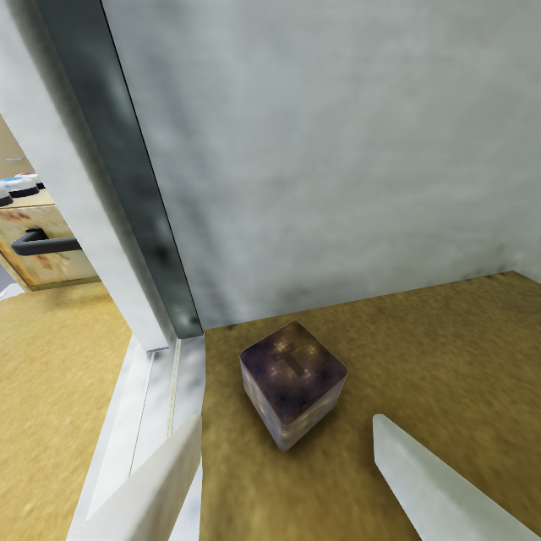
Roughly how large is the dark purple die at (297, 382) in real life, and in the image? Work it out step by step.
Physical size ≈ 4.5 cm
Edge pixels: (269, 334), (319, 419)
Size in pixels = √((319 - 269)² + (419 - 334)²) = 99 px
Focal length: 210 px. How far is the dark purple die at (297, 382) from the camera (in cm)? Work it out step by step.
Distance from the camera = focal length × physical size / size in pixels = 210 × 4.5 / 99 = 9.5 cm
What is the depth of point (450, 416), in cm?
11.0
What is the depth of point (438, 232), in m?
0.155
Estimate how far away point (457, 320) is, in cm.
16.0
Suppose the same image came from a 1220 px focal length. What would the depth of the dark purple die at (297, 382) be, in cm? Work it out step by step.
Distance from the camera = focal length × physical size / size in pixels = 1220 × 4.5 / 99 = 55.5 cm
